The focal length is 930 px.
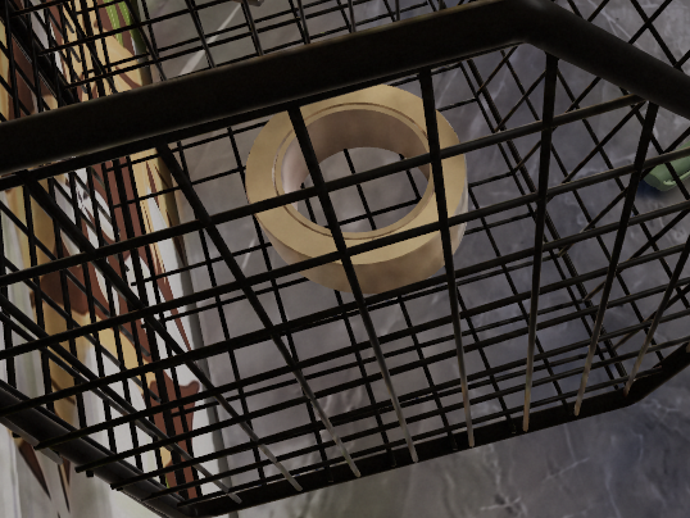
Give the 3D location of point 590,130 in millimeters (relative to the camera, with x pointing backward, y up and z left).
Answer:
(-201, 28, -53)

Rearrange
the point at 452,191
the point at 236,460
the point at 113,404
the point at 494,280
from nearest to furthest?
the point at 113,404 → the point at 452,191 → the point at 236,460 → the point at 494,280

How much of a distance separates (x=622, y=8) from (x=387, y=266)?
0.472 metres

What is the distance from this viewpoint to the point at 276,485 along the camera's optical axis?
0.620 ft

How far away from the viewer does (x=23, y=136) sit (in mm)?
79

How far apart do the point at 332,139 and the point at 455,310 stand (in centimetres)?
10.2

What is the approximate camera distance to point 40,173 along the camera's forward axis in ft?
0.275

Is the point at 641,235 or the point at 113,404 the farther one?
the point at 641,235

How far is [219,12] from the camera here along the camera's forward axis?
655 millimetres

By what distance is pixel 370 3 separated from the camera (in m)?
0.637

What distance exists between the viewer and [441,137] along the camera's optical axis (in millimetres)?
206

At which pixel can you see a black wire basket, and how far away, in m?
(289, 81), 0.080 m

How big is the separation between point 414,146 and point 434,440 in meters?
0.068

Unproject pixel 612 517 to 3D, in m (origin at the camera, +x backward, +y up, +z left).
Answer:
(-0.439, -0.123, -0.127)

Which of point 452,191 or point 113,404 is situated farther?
point 452,191

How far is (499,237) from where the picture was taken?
1.729ft

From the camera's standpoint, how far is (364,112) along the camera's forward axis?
215 mm
